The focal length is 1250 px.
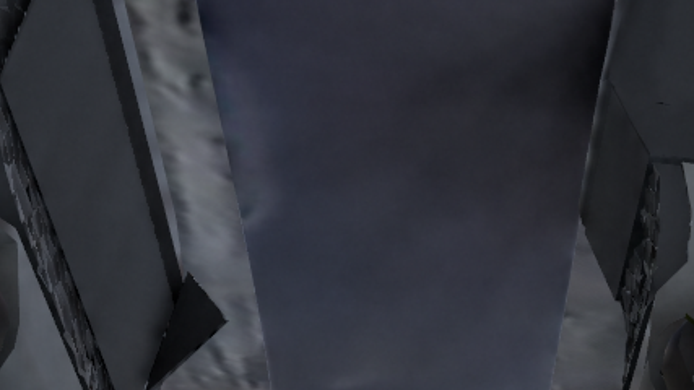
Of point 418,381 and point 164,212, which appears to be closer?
point 164,212

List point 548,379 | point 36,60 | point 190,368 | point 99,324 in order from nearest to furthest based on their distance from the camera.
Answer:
point 36,60, point 99,324, point 548,379, point 190,368

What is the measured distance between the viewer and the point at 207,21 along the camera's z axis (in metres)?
0.126

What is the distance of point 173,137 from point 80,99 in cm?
13.0

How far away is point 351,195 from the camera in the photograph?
0.147m

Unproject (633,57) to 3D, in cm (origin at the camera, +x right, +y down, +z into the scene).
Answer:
(2.5, -1.2, 11.0)

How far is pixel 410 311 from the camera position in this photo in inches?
6.57

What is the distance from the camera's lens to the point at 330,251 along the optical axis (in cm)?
15.7

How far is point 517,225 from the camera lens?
15.1 cm

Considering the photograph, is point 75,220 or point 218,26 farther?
point 218,26

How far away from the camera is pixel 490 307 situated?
0.166m

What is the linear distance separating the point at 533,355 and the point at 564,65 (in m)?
0.059

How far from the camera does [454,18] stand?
124 mm

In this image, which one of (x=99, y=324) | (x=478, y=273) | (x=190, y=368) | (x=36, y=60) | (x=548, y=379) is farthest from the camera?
(x=190, y=368)

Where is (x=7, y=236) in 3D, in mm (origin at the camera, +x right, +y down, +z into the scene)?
(-23, 3, 88)

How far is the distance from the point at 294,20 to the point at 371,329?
5.9cm

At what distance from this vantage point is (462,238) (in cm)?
15.3

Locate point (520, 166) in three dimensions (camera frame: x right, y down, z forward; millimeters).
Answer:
(20, -3, 142)

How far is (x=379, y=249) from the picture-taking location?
0.511 feet

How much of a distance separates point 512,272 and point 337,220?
2.4cm

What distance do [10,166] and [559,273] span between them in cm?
8.8

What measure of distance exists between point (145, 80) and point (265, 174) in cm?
8.0

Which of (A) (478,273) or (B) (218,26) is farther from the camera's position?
(A) (478,273)
